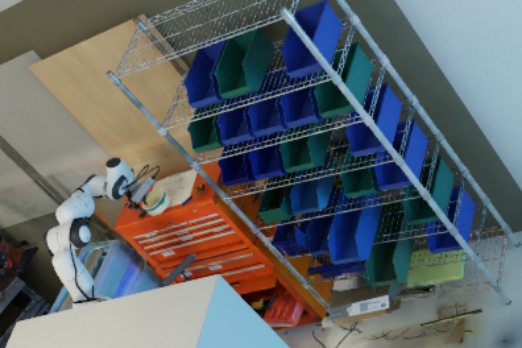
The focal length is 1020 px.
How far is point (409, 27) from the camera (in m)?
3.99
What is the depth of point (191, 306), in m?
2.81
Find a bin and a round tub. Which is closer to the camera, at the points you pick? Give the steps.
Bin: pixel (243, 74), depth: about 411.2 cm
Round tub: pixel (153, 206), depth: about 470.4 cm
Compare the depths: 411.2 < 470.4
Closer to the camera: bin
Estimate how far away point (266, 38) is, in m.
4.07
